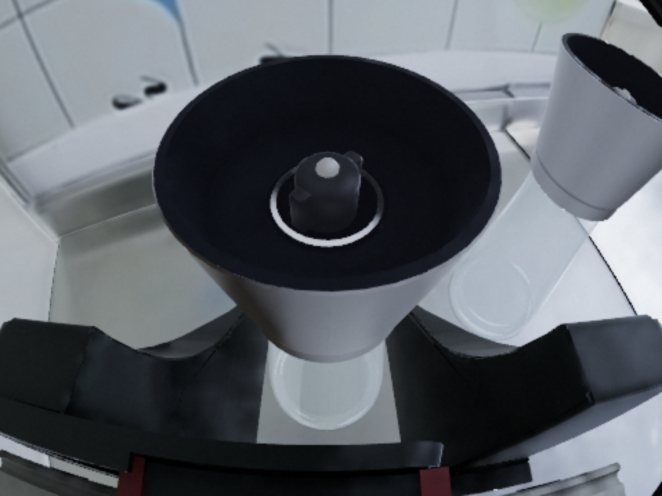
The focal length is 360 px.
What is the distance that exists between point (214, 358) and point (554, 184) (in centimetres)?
13.4

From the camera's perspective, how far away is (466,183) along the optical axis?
0.217 ft

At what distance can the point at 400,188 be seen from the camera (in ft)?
0.25

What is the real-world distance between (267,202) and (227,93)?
1.02 inches

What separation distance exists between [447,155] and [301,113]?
0.121 feet

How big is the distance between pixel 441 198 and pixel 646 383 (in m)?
0.05

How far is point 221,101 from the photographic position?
0.236ft

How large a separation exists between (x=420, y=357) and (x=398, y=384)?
3.2 cm

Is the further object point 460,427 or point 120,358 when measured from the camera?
point 460,427

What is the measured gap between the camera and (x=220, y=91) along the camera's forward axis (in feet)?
0.23

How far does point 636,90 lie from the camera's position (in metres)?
0.11

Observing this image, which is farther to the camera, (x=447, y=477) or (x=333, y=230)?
(x=333, y=230)

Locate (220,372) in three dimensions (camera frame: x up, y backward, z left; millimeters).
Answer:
(-30, -83, 27)

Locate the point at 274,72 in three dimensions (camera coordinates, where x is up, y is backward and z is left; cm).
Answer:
(4.0, -7.6, 1.3)

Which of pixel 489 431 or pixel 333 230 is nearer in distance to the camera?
pixel 489 431

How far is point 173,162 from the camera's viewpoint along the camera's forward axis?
0.197ft

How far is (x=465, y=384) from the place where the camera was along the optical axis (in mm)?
63

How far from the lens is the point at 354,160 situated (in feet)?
0.23

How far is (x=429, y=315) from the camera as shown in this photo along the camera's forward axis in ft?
0.34

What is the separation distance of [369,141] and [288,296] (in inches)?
2.09

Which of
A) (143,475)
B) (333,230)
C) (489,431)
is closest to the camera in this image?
(143,475)

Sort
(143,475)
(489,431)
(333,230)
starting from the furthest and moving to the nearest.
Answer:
(333,230) > (489,431) > (143,475)

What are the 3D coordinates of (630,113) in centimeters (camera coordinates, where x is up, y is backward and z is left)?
(4.1, -7.7, -8.9)
